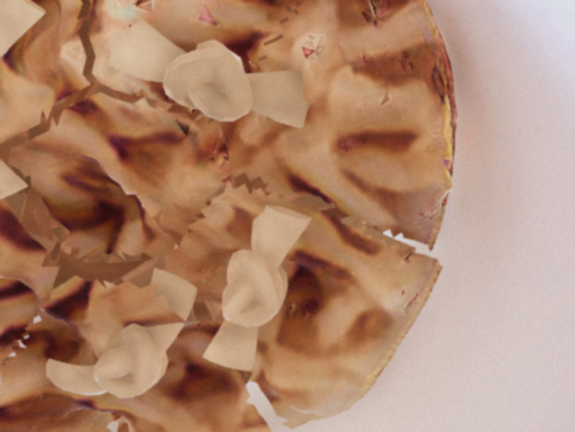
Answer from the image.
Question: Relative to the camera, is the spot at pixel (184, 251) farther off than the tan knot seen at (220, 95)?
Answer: yes

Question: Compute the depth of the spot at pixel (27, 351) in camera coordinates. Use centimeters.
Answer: Estimated at 26.1 cm.

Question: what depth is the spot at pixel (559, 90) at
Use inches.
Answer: Approximately 6.3 in.

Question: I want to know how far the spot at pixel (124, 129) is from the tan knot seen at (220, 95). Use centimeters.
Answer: 4.3 cm

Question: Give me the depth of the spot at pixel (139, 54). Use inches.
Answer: The depth is 8.3 in.

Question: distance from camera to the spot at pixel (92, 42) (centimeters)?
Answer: Looks like 21.5 cm.

